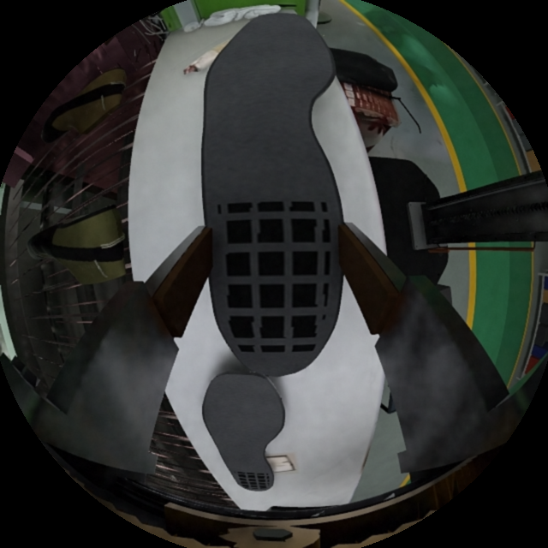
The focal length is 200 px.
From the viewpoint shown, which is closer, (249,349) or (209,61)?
(249,349)

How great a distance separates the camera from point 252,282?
0.266 ft

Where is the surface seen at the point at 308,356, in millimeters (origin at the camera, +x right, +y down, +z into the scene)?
(16, 37, 83)

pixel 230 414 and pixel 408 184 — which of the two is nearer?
pixel 230 414

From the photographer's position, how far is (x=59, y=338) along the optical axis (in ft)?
1.482

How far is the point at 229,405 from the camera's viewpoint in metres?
0.161

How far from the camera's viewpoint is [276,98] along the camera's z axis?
8.2cm

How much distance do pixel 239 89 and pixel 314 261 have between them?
11.4cm

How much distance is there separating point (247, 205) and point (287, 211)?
0.056 feet

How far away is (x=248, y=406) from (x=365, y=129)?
2.114 ft

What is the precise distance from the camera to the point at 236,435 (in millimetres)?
170

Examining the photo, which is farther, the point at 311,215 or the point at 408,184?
the point at 408,184

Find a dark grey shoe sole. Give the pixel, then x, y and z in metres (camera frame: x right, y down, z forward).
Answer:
(267, 319), at (-0.003, 0.019, 0.082)

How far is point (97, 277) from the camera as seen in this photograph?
0.642ft

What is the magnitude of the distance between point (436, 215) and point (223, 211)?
723mm

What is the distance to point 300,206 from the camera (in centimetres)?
7.9

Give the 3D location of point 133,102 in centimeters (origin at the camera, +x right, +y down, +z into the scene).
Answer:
(-49.0, -59.8, 37.3)

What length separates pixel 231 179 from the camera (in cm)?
8.0

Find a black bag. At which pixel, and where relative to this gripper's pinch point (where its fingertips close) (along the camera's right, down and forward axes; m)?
[376,74], offset (0.287, -0.548, 0.212)
